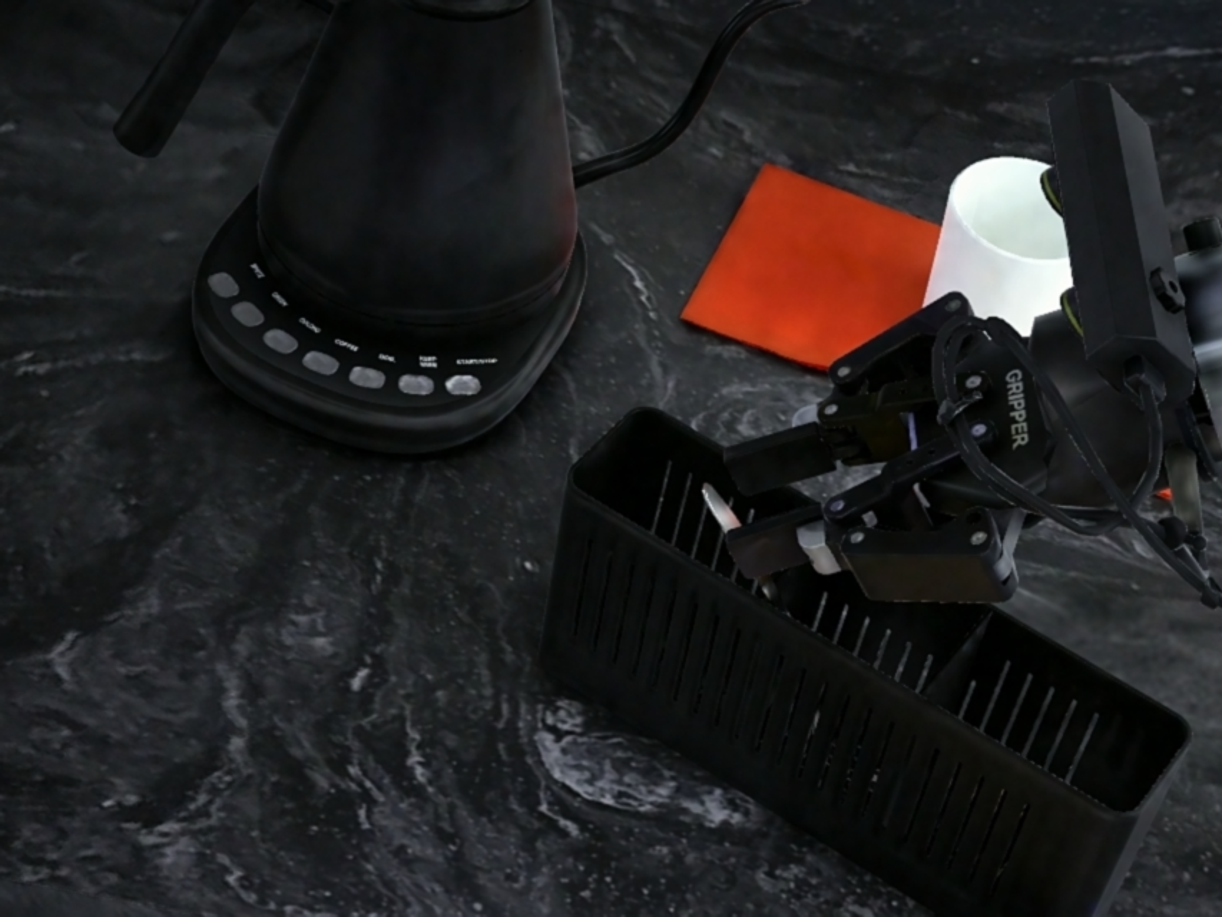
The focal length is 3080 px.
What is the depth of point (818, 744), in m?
1.194
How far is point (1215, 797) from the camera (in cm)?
128.6
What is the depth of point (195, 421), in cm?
132.9
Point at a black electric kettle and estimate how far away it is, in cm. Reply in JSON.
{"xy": [427, 148], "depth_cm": 128.5}
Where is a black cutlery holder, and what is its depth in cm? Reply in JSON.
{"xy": [702, 618], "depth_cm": 118.8}
